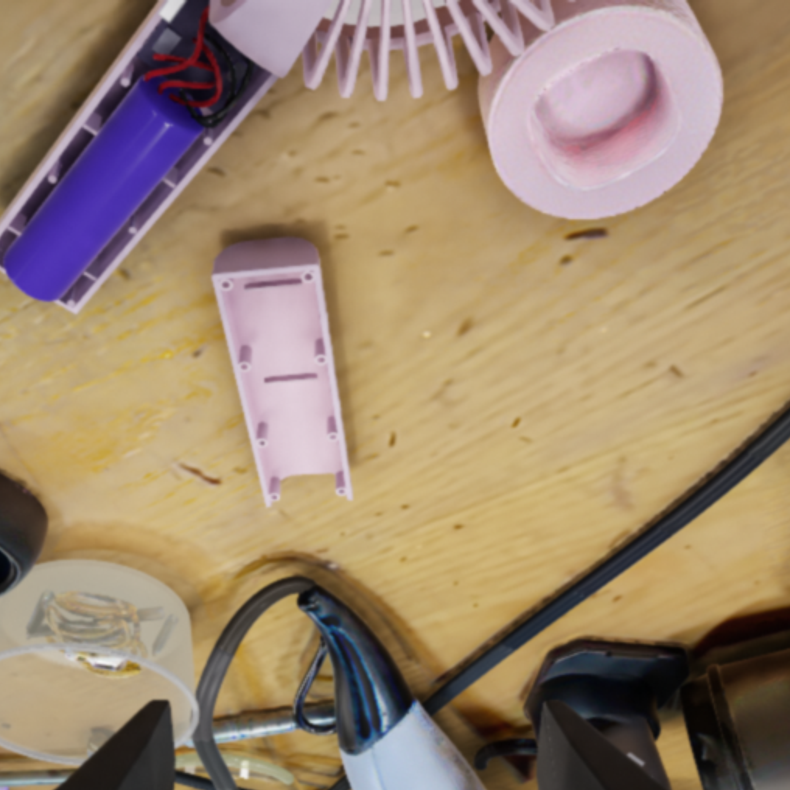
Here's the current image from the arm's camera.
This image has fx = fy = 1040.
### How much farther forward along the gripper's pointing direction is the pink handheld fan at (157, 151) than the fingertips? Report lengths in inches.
Roughly 2.7 in.

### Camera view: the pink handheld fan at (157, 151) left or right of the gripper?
Left.

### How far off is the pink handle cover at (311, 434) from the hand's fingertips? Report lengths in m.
Roughly 0.122 m.

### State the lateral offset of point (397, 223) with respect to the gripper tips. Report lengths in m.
0.010 m to the right.

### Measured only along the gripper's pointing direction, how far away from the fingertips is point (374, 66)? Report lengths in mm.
Roughly 63 mm.

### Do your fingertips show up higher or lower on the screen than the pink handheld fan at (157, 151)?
Lower.

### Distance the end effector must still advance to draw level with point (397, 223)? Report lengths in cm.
Roughly 10.2 cm.

